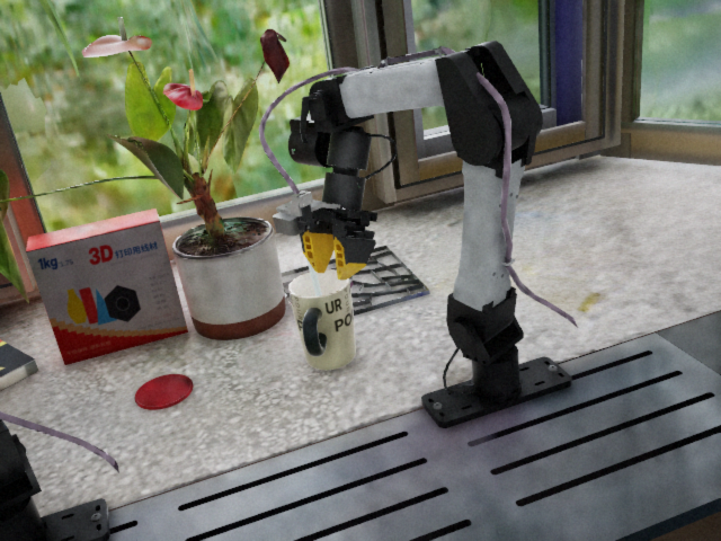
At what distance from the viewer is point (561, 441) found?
931 millimetres

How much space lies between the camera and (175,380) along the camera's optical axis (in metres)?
1.16

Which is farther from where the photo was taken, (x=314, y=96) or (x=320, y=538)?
(x=314, y=96)

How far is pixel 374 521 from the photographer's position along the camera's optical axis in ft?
2.78

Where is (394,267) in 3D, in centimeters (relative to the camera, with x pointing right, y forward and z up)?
(6.5, 142.8, 0.5)

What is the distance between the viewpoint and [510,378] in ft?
3.25

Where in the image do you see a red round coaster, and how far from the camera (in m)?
[159, 398], 1.121 m

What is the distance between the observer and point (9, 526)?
828 mm

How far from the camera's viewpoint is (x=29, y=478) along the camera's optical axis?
2.774 feet

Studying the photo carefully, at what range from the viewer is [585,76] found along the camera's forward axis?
1.66 meters

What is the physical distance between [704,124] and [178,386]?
50.48 inches

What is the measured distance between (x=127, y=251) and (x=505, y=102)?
2.199 feet

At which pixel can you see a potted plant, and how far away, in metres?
(222, 302), 1.226 metres

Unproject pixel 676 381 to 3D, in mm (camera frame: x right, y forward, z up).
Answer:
(421, 1010, -148)

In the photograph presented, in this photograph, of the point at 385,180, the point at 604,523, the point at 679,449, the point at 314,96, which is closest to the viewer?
the point at 604,523

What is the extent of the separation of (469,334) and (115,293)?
0.60 metres

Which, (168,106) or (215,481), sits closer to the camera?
(215,481)

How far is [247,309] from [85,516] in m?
0.43

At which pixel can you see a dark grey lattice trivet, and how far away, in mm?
[371,308], 1288 mm

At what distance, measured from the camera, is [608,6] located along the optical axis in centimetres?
163.1

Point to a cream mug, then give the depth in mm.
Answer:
[323, 343], 1094 mm
